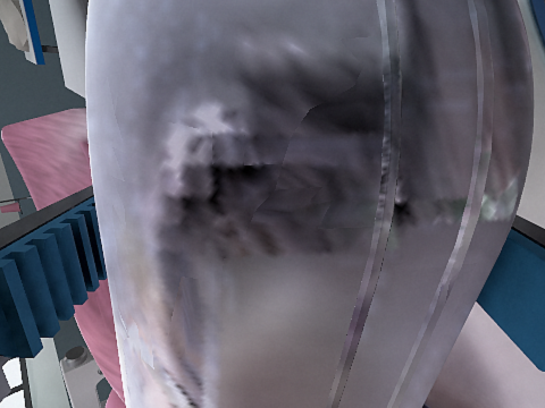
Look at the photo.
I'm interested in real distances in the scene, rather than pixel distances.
The distance separating pixel <31, 309> and pixel <396, 83> is roughly 6 cm.
The depth of pixel <396, 83> is 3 cm.
Depth-wise, of pixel <186, 13> and pixel <68, 151>, the nearer is pixel <186, 13>.
From the viewpoint of this photo, pixel <207, 280> is 4 cm away.
The camera is separated from pixel <31, 309> by 5 cm.
By my estimate, pixel <209, 6> is 3 cm from the camera.
